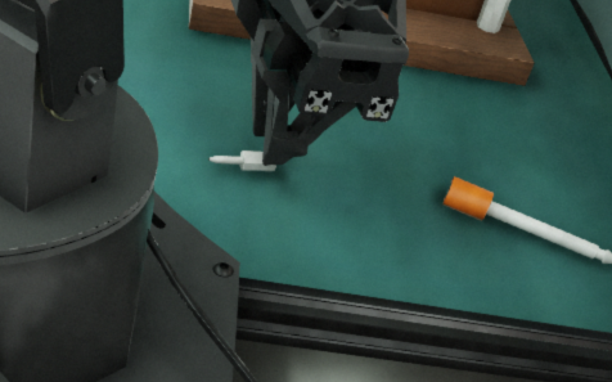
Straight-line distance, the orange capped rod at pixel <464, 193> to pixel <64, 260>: 11.1 in.
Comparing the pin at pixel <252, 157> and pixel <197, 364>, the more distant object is the pin at pixel <252, 157>.
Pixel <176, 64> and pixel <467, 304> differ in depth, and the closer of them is pixel <467, 304>.
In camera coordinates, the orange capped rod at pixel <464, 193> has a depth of 20.9 in.
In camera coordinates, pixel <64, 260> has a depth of 11.8 in.
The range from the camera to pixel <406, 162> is 22.4 in.
